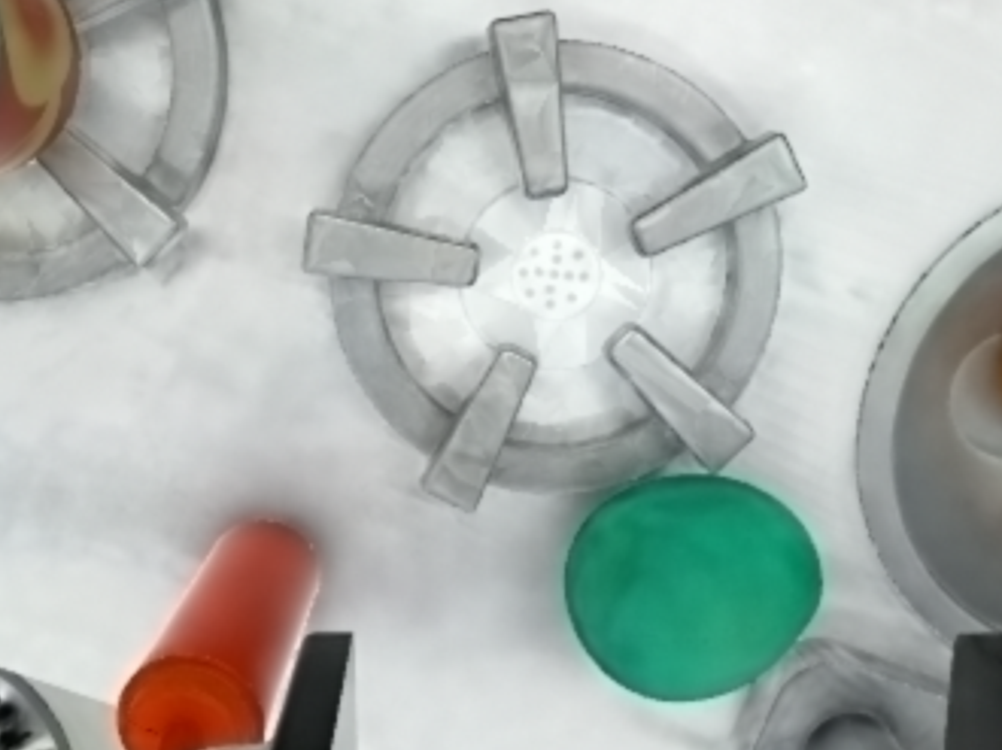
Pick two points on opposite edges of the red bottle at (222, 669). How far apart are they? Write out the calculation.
True size: about 3.4 cm
Opposite edges: (161, 630), (276, 703)
Apparent size = sqrt((276 - 161)^2 + (703 - 630)^2) = 136 px
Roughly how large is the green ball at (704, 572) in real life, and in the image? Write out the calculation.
True size: about 6.8 cm
Opposite edges: (588, 655), (792, 510)
Apparent size = sqrt((792 - 588)^2 + (655 - 510)^2) = 250 px
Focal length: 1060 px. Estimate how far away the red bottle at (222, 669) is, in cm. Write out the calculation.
Distance = focal length * true size / apparent size = 1060 * 3.4 / 136 = 26.5 cm
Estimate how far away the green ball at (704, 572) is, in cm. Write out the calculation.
Distance = focal length * true size / apparent size = 1060 * 6.8 / 250 = 28.8 cm
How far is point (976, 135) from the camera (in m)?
0.311
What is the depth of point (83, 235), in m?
0.302
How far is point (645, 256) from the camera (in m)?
0.297
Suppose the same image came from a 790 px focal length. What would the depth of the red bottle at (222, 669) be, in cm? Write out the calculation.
Distance = focal length * true size / apparent size = 790 * 3.4 / 136 = 19.8 cm
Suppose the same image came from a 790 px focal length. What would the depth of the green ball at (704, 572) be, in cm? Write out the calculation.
Distance = focal length * true size / apparent size = 790 * 6.8 / 250 = 21.5 cm
